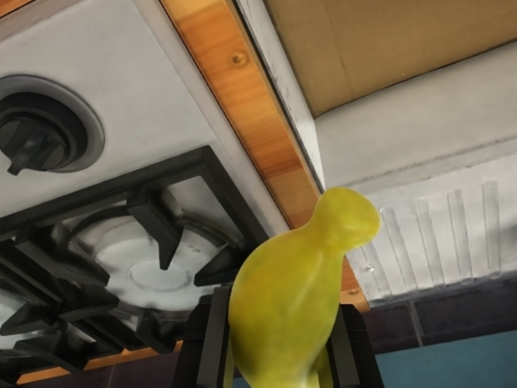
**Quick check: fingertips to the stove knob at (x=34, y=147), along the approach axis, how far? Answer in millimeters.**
Around 43 mm to go.

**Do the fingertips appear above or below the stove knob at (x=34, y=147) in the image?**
In the image, the fingertips are below the stove knob at (x=34, y=147).

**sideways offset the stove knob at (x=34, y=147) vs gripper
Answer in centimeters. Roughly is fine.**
Just about 9 cm to the left.

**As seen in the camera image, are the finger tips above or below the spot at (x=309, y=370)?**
The finger tips appear above the spot at (x=309, y=370) in the camera image.

